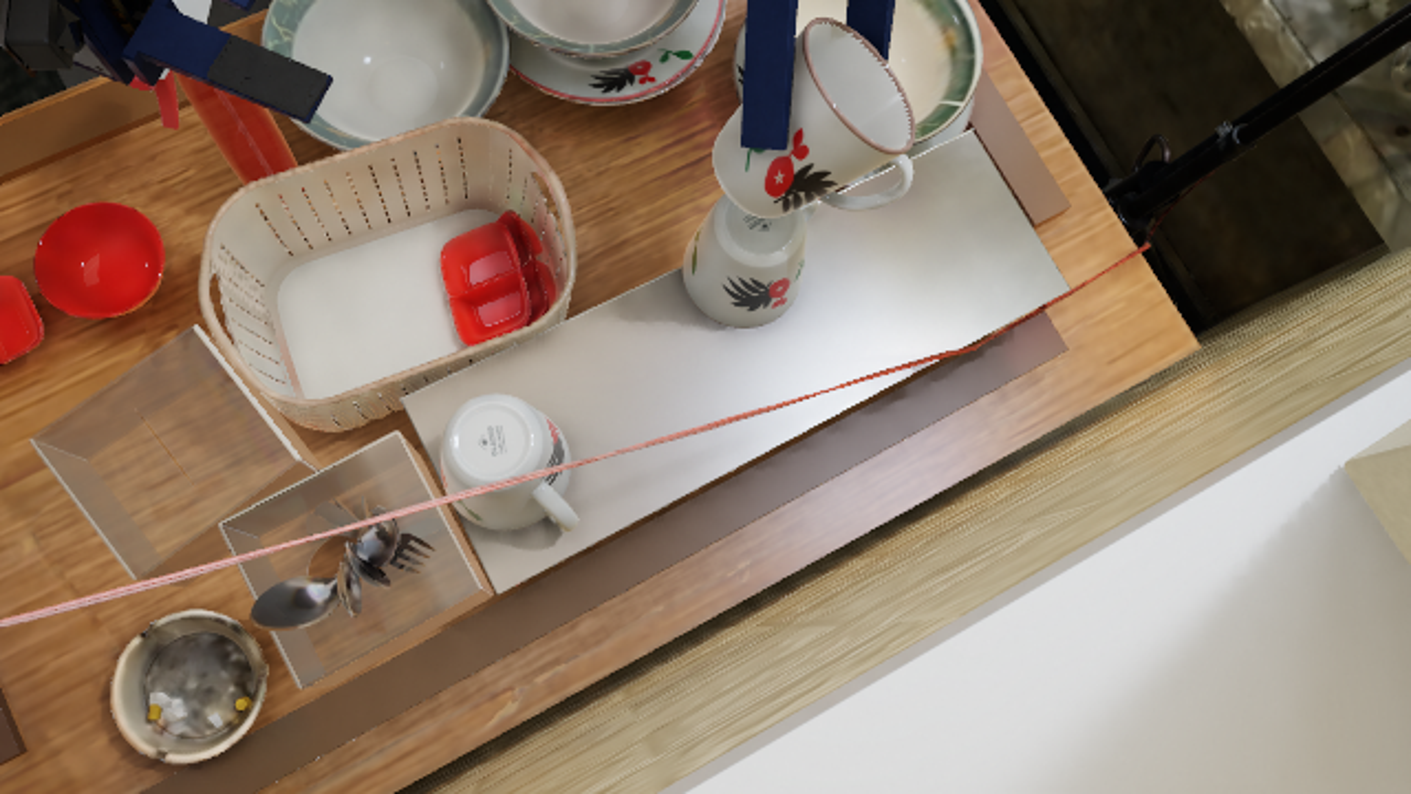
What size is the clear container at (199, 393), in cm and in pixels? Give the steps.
Actual size ≈ 11.7 cm
Opposite edges: (110, 380), (217, 522)
Size in the image = √((217 - 110)² + (522 - 380)²) = 178 px
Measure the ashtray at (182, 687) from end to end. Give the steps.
Actual size ≈ 9.9 cm
Opposite edges: (110, 687), (266, 687)
Size in the image = 266 - 110 = 156 px
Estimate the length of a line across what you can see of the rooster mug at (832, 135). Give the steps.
Actual size ≈ 10.6 cm
Opposite edges: (766, 217), (890, 66)
Size in the image = √((890 - 766)² + (217 - 66)²) = 195 px
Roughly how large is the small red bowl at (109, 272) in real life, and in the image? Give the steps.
Actual size ≈ 8.4 cm
Opposite edges: (99, 202), (99, 319)
Size in the image = 319 - 202 = 117 px
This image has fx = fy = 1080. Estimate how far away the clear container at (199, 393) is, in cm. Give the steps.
Distance = focal length × actual size / size in the image = 1080 × 11.7 / 178 = 71.0 cm
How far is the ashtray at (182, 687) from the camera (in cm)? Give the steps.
Distance = focal length × actual size / size in the image = 1080 × 9.9 / 156 = 68.5 cm
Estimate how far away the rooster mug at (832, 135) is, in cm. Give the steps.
Distance = focal length × actual size / size in the image = 1080 × 10.6 / 195 = 58.7 cm
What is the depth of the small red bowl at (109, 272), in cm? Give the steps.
Distance = focal length × actual size / size in the image = 1080 × 8.4 / 117 = 77.5 cm
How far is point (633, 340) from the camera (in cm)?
73.0
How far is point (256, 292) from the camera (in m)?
0.776
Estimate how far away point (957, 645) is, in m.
0.241
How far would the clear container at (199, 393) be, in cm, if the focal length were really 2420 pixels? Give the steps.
Distance = focal length × actual size / size in the image = 2420 × 11.7 / 178 = 159.1 cm
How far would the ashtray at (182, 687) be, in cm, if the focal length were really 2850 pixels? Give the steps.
Distance = focal length × actual size / size in the image = 2850 × 9.9 / 156 = 180.9 cm
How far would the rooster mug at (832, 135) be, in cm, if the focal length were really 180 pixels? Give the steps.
Distance = focal length × actual size / size in the image = 180 × 10.6 / 195 = 9.8 cm
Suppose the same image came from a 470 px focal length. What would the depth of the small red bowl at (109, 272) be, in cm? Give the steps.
Distance = focal length × actual size / size in the image = 470 × 8.4 / 117 = 33.7 cm
